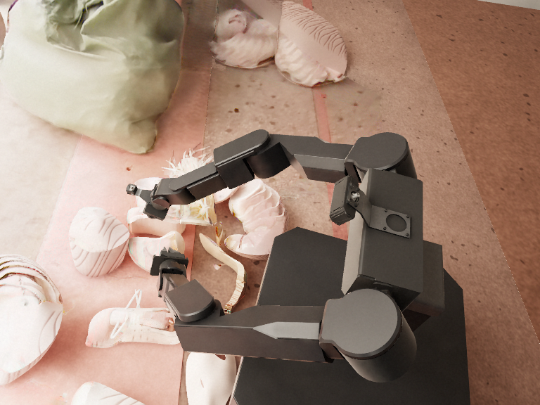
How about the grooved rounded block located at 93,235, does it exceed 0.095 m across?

yes

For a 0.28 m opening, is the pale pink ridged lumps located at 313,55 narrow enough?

no

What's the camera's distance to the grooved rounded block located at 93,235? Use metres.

1.31 m

